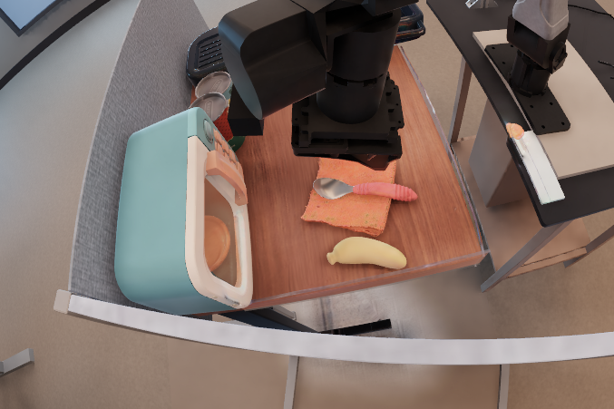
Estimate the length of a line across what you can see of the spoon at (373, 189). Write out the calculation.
Real size ≈ 13.1 cm
Edge pixels: (313, 188), (414, 191)
Apparent size = √((414 − 313)² + (191 − 188)²) = 101 px
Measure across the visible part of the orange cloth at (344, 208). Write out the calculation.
Real size ≈ 10.5 cm
Edge pixels: (309, 200), (387, 218)
Apparent size = √((387 − 309)² + (218 − 200)²) = 80 px
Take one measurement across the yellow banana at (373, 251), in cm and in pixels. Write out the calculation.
Real size ≈ 8.0 cm
Edge pixels: (333, 249), (402, 254)
Apparent size = √((402 − 333)² + (254 − 249)²) = 69 px
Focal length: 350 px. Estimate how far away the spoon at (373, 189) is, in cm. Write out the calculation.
Distance from the camera = focal length × real size ÷ apparent size = 350 × 13.1 ÷ 101 = 45.4 cm
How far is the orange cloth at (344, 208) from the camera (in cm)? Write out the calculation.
Distance from the camera = focal length × real size ÷ apparent size = 350 × 10.5 ÷ 80 = 45.9 cm
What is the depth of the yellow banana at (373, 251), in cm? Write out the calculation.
Distance from the camera = focal length × real size ÷ apparent size = 350 × 8.0 ÷ 69 = 40.6 cm
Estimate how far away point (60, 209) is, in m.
1.638
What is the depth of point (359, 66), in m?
0.223
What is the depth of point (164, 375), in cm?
115.5
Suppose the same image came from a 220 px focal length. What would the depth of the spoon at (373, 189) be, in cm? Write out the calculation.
Distance from the camera = focal length × real size ÷ apparent size = 220 × 13.1 ÷ 101 = 28.5 cm
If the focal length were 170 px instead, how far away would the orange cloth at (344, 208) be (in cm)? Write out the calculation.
Distance from the camera = focal length × real size ÷ apparent size = 170 × 10.5 ÷ 80 = 22.3 cm
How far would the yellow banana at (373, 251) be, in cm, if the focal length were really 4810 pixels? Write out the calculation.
Distance from the camera = focal length × real size ÷ apparent size = 4810 × 8.0 ÷ 69 = 557.7 cm
